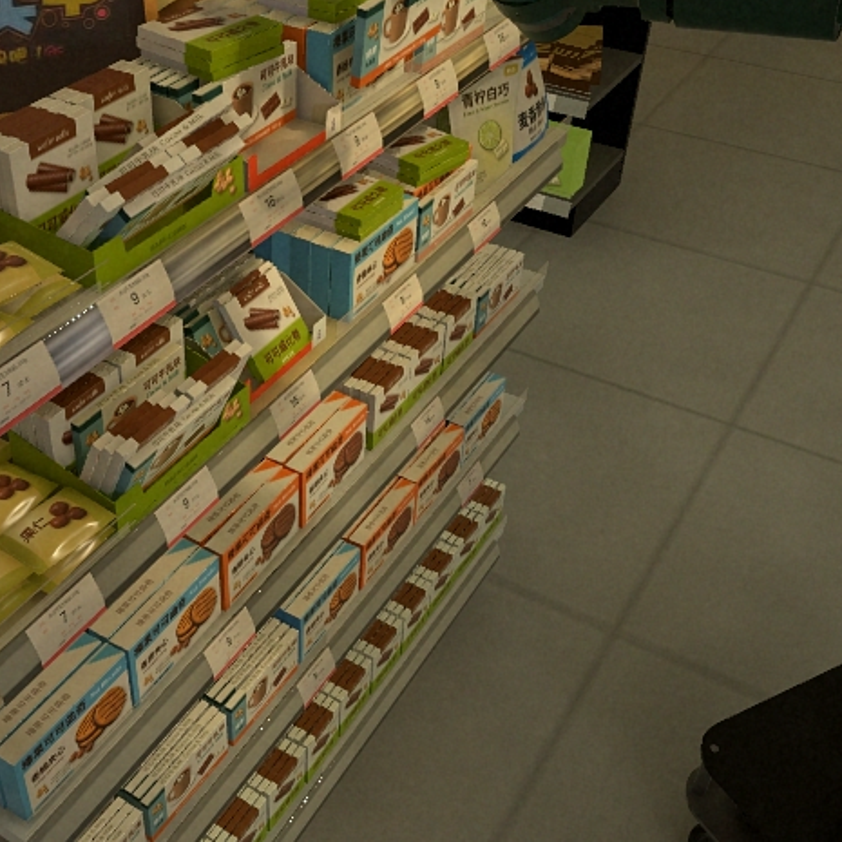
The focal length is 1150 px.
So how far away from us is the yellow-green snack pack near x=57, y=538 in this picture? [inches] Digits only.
40.1
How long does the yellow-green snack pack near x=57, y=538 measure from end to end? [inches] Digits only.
3.5
